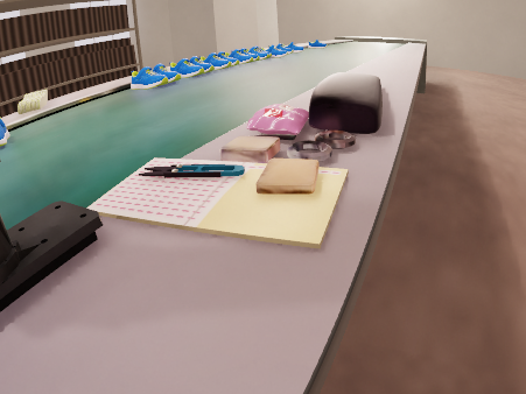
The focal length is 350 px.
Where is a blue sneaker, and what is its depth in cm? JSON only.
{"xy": [147, 78], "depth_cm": 116.0}
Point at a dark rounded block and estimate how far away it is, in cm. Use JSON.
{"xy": [349, 108], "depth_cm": 42.8}
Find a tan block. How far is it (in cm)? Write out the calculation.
Location: (251, 145)
Edge pixels: (219, 149), (279, 149)
Span in the image = 279 - 219 = 60 px
True span: about 6.7 cm
Distance from the camera = focal length * true span / span in the image = 350 * 6.7 / 60 = 39.1 cm
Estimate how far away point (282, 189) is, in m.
0.289
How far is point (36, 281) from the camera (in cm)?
20.2
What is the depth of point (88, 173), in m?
0.449
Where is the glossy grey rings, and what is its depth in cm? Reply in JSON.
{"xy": [345, 136], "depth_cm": 41.3}
